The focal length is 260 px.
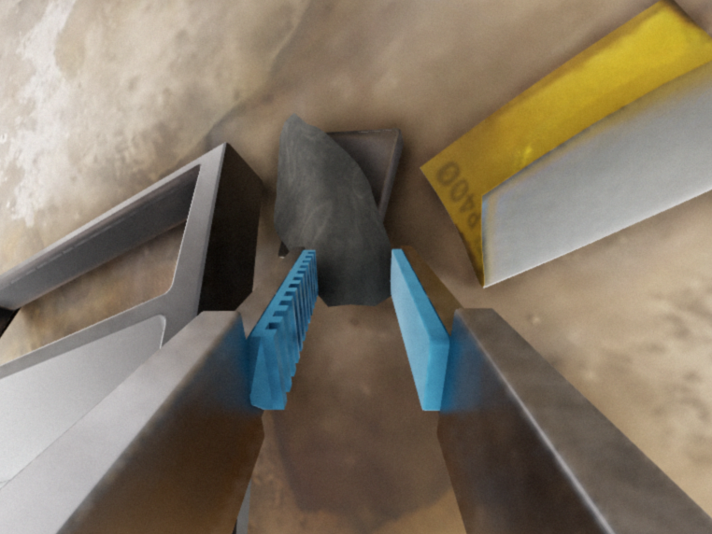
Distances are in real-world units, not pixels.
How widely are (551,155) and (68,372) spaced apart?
0.167 m

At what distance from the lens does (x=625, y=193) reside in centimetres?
7.0

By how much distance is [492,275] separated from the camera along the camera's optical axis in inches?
3.59

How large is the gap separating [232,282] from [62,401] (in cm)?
8.2

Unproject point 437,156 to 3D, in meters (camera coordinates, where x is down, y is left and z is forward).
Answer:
(-0.047, -0.035, 0.111)

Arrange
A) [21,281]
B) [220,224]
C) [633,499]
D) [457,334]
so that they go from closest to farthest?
[633,499], [457,334], [220,224], [21,281]

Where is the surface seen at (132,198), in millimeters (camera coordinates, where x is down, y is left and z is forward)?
(-37, 121, 141)

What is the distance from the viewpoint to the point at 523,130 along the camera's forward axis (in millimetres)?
105

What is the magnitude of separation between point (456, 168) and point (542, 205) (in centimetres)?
5.2

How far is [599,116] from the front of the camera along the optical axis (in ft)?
0.325

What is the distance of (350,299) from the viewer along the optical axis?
0.086 metres

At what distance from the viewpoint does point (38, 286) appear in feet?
0.559

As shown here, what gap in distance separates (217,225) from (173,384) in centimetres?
8.5

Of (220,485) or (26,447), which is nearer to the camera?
(220,485)

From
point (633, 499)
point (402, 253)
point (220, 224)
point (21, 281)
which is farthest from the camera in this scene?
point (21, 281)

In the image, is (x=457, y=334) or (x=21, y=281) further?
(x=21, y=281)

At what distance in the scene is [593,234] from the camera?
8.4 cm

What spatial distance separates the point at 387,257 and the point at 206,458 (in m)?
0.074

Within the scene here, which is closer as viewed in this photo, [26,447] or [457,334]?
[457,334]

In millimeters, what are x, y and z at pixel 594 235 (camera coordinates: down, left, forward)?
(-10, -78, 85)

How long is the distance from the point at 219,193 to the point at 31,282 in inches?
6.65

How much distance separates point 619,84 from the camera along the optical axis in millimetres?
97

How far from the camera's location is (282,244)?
0.409 feet
